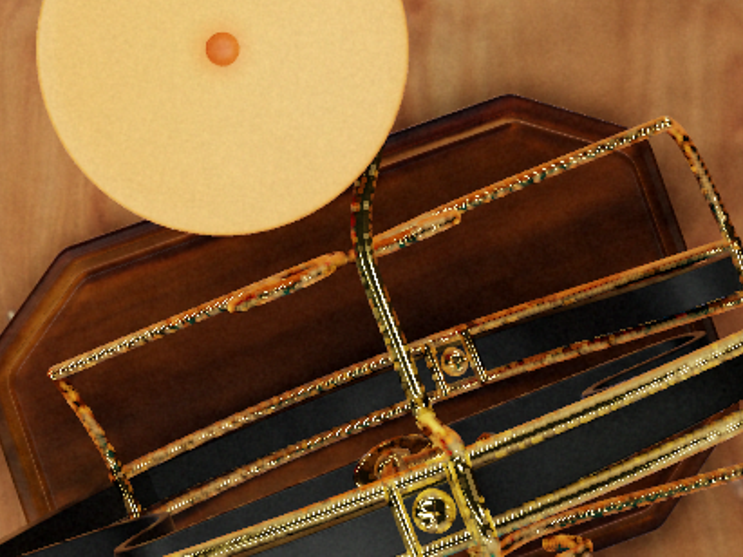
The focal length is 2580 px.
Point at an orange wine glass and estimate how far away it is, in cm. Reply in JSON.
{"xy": [241, 105], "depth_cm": 52.6}
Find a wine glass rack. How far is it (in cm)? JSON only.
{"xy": [389, 373], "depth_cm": 76.3}
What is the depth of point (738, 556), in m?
0.799
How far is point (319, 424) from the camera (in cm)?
76.5
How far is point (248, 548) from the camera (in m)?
0.508
